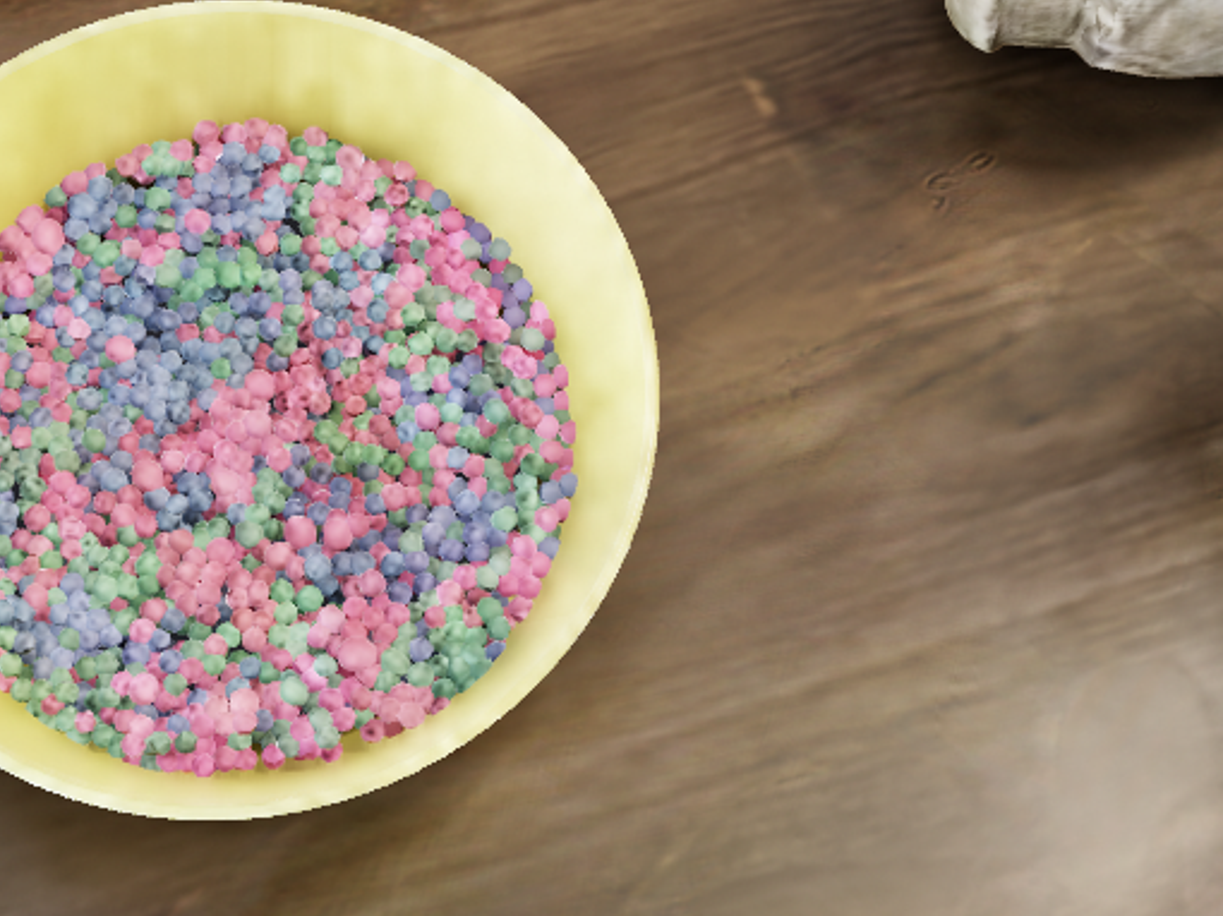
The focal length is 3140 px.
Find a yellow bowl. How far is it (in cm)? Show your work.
Location: (8, 137)
Edges: (225, 0), (225, 820)
Apparent size = 820 - 0 = 820 px
True size ≈ 17.4 cm
Depth = focal length × true size / apparent size = 3140 × 17.4 / 820 = 66.6 cm
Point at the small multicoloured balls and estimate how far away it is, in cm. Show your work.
Location: (392, 322)
Edges: (362, 341), (508, 244)
Apparent size = √((508 - 362)² + (341 - 244)²) = 175 px
True size ≈ 3.8 cm
Depth = focal length × true size / apparent size = 3140 × 3.8 / 175 = 68.2 cm
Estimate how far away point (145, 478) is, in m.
0.660
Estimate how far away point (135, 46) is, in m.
0.664
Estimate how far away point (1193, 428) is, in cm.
69.8
